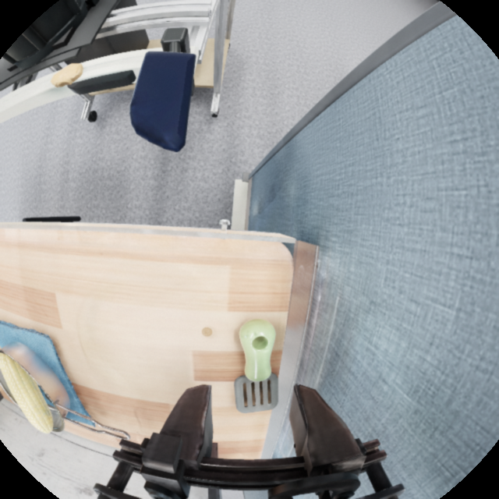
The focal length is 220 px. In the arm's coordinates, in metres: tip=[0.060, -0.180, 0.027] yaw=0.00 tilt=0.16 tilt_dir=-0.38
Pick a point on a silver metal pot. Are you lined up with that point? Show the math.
Silver metal pot: pixel (44, 373)
Spot straight below the gripper: (239, 346)
Offset right in the image ≈ -0.170 m
Offset up in the image ≈ -0.031 m
Image right, in the arm's axes = (cos(yaw), sin(yaw)) = (cos(0.00), sin(0.00)) = (1.000, 0.000)
Image up, in the arm's axes = (-sin(yaw), cos(yaw)) = (0.000, 1.000)
Move = offset right × image right + offset up × image up = -0.170 × (1.000, 0.000) + (-0.031) × (0.000, 1.000) = (-0.170, -0.031) m
Target = tip + move = (0.060, -0.180) + (-0.170, -0.031) = (-0.110, -0.211) m
Distance to move = √((-0.170)² + (-0.031)²) = 0.173 m
Lined up (within 0.02 m)? 0.173 ≥ 0.02, so no
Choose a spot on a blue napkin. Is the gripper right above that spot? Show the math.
Blue napkin: pixel (36, 345)
Spot straight below the gripper: (239, 346)
Offset right in the image ≈ -0.180 m
Offset up in the image ≈ -0.010 m
Image right, in the arm's axes = (cos(yaw), sin(yaw)) = (cos(0.00), sin(0.00)) = (1.000, 0.000)
Image up, in the arm's axes = (-sin(yaw), cos(yaw)) = (0.000, 1.000)
Move = offset right × image right + offset up × image up = -0.180 × (1.000, 0.000) + (-0.010) × (0.000, 1.000) = (-0.180, -0.010) m
Target = tip + move = (0.060, -0.180) + (-0.180, -0.010) = (-0.120, -0.190) m
Distance to move = √((-0.180)² + (-0.010)²) = 0.180 m
Lined up (within 0.02 m)? 0.180 ≥ 0.02, so no
